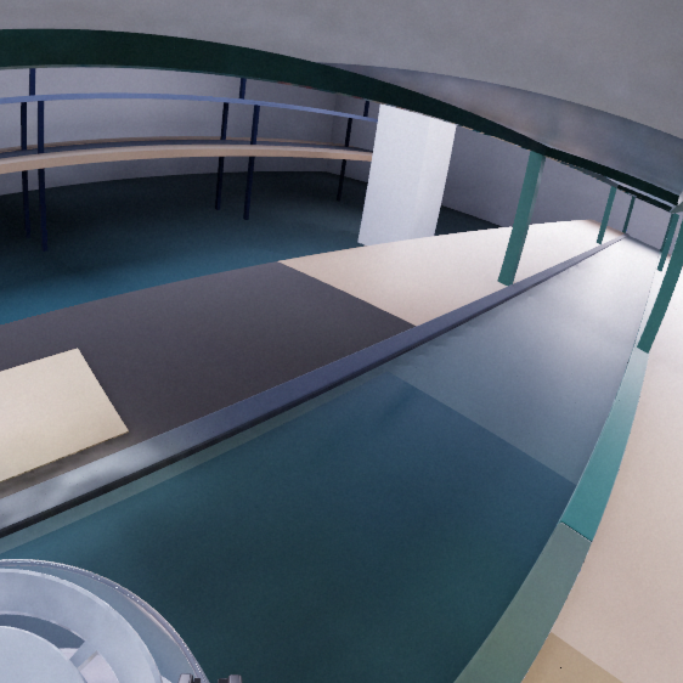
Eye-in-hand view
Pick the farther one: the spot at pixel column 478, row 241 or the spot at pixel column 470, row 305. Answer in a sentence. That's the spot at pixel column 478, row 241.
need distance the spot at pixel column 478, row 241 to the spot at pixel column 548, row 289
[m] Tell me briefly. About 0.46 m, straight-line.
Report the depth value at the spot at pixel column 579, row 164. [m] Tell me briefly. Roughly 1.12 m from the viewpoint.
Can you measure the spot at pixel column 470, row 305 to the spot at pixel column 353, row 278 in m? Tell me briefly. Just about 0.28 m.
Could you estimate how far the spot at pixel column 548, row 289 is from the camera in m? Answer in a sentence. The depth is 1.45 m.
